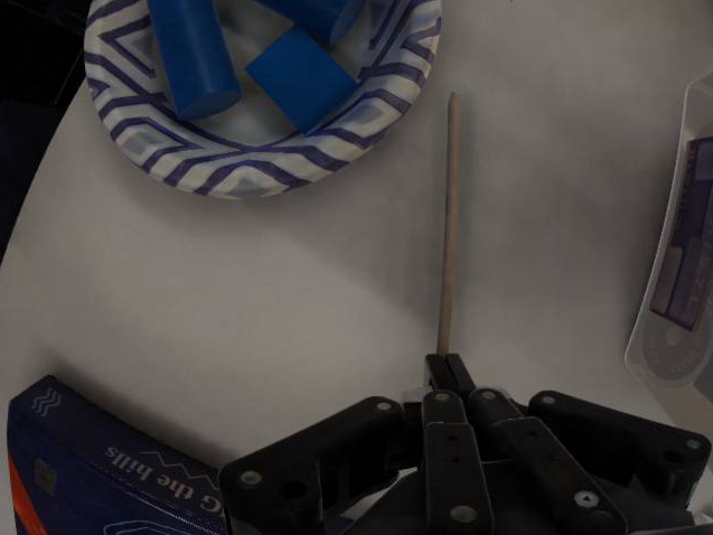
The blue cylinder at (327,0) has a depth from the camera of 13 centimeters.
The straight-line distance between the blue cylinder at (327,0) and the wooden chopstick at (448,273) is 11 centimeters.
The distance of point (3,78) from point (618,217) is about 41 centimeters.
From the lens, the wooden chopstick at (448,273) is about 16 centimeters away.
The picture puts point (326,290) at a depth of 19 centimeters.
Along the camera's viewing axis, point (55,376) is 21 centimeters out.
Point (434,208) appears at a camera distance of 18 centimeters.
